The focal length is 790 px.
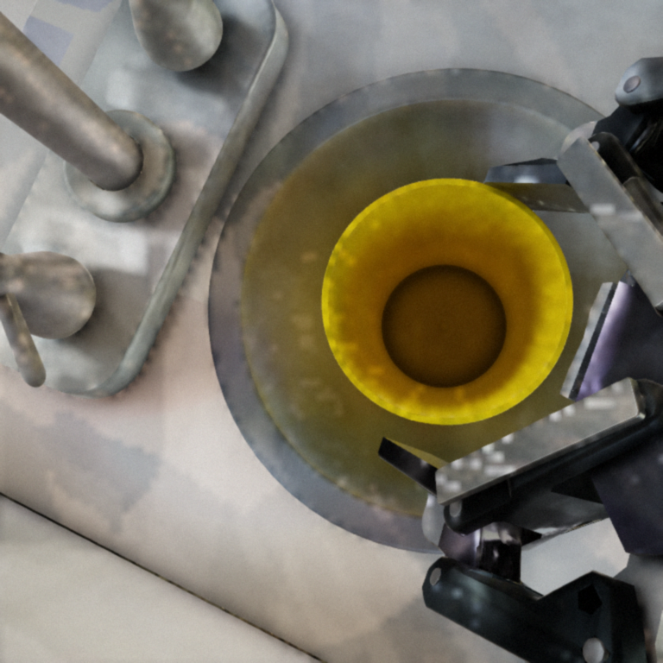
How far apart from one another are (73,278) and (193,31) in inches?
3.41

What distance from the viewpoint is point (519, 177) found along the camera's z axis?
0.232 m

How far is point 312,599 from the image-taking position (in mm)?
261

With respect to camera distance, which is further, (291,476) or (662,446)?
(291,476)

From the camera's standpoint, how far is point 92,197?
10.25 inches

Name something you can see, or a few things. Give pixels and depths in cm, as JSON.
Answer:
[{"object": "yellow container", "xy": [416, 289], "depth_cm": 32.7}]

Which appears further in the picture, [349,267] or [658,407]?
[349,267]

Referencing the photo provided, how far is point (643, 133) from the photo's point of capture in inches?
8.00

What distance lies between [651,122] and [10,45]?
157 mm

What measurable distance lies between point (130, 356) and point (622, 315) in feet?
0.522

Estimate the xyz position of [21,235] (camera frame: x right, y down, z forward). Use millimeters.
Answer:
(-107, -33, 271)

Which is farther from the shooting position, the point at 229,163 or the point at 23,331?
the point at 229,163

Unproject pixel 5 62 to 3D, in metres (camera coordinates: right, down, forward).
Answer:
(-0.075, -0.062, 0.180)

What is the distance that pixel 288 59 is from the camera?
0.283 metres

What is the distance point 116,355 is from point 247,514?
2.73 inches

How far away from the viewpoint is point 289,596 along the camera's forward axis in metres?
0.262

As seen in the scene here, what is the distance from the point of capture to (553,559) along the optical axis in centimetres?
25.3

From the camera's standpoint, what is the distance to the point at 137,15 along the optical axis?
241 millimetres
